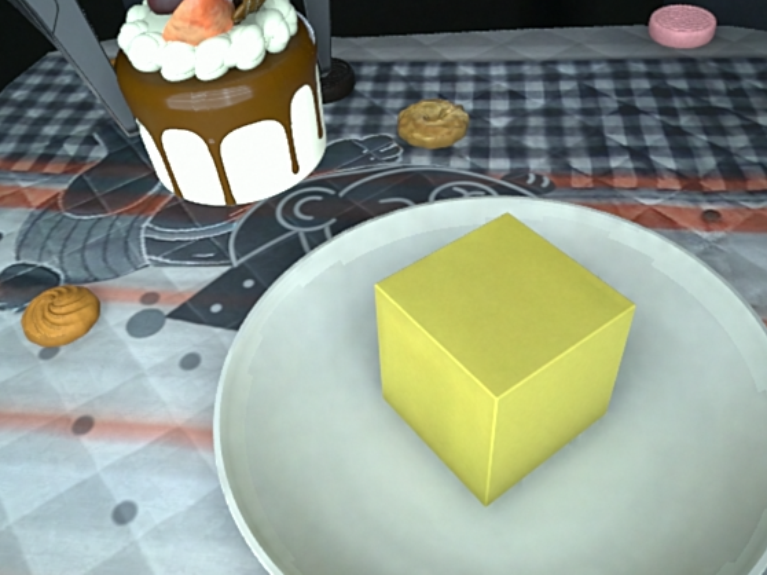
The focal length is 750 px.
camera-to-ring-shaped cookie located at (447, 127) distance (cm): 40.5
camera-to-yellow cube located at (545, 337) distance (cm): 22.3
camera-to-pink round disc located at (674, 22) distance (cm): 46.5
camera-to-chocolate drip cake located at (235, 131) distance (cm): 22.5
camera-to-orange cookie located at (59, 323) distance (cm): 32.1
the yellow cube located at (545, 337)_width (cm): 8.3
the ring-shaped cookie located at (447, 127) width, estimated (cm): 3.9
